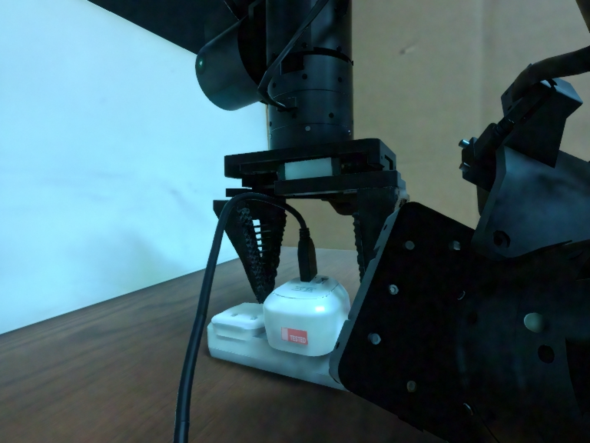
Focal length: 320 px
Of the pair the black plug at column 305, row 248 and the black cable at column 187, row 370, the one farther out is the black plug.
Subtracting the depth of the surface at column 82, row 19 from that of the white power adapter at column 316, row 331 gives -18.2 centimetres.
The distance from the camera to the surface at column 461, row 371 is 8.2 centimetres.
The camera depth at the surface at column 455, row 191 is 54.7 centimetres.
